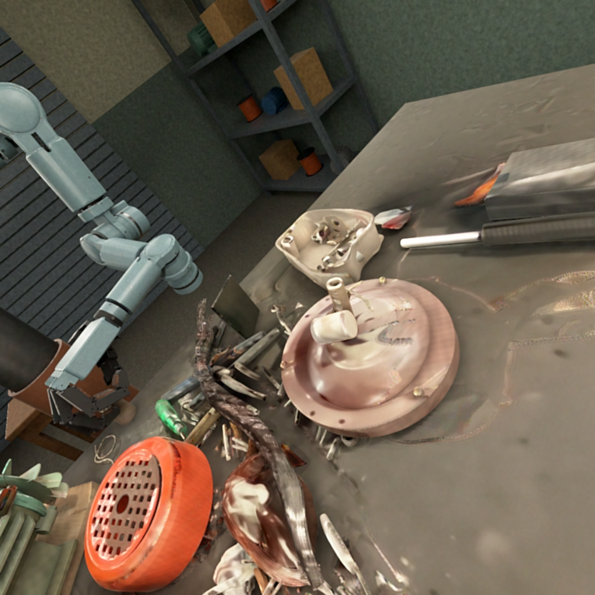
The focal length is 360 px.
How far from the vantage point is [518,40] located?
1420 millimetres

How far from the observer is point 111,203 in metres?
0.781

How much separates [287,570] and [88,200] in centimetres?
74.5

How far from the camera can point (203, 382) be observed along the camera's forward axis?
0.478 metres

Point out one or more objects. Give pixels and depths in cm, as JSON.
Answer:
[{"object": "dark wire hank", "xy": [282, 477], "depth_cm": 33.7}, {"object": "orange fan cover", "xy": [164, 555], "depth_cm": 34.8}, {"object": "dark grey ribbed cylinder", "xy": [563, 232], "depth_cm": 38.0}, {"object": "green screwdriver", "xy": [162, 411], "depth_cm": 52.6}, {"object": "dark plate", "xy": [237, 310], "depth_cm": 56.1}, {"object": "pinkish domed motor component", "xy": [376, 346], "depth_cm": 36.2}]

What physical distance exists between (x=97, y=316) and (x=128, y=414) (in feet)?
0.571

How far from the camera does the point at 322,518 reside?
0.315 meters

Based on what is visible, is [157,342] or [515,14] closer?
[515,14]

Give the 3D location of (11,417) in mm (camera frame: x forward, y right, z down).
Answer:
(1599, -1277, 536)

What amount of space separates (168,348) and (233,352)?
75.87 inches

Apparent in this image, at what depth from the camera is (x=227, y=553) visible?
0.348 meters

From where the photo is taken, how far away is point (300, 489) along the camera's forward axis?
12.96 inches

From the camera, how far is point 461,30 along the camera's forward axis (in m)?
1.525

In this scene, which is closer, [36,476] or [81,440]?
[36,476]

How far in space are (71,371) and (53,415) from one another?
4.06 inches

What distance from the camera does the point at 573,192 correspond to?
0.392 metres

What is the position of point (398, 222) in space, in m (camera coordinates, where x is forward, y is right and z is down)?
(0.555, 0.156, -0.117)
